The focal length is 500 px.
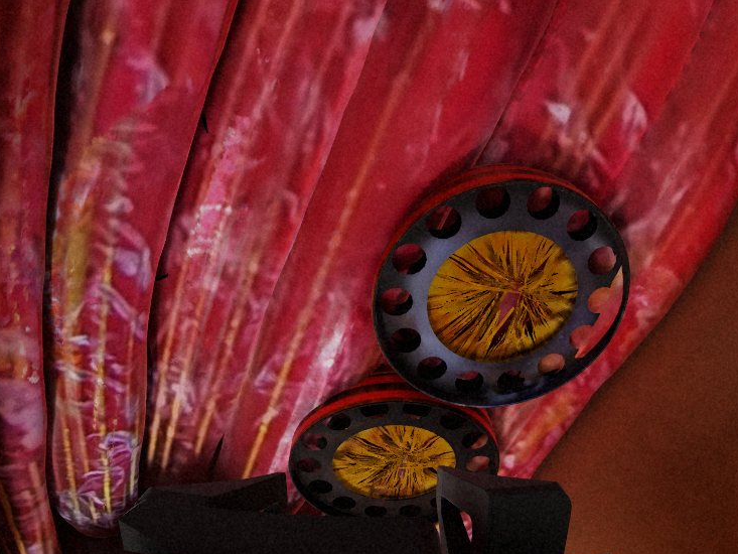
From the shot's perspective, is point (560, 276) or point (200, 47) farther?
point (560, 276)

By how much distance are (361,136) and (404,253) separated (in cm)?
7.5

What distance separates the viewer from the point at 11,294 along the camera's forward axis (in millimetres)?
191

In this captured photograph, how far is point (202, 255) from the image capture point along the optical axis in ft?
0.982

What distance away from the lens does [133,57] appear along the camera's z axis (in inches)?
7.25

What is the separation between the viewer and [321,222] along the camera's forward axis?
11.46 inches

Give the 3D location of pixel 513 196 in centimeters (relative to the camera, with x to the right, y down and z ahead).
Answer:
(8.1, -4.5, 27.0)

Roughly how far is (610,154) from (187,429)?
381 mm

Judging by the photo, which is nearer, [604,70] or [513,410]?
[604,70]

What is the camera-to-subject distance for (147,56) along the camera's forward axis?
18.7 centimetres

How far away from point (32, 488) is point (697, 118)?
492mm

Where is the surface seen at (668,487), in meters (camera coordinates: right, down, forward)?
(0.165, 0.119, 0.228)

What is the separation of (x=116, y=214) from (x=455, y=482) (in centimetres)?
19.4

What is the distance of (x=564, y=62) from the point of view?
9.74 inches

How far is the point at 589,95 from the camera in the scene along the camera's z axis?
9.85 inches

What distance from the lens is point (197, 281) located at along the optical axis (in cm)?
31.0

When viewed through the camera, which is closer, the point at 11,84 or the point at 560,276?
the point at 11,84

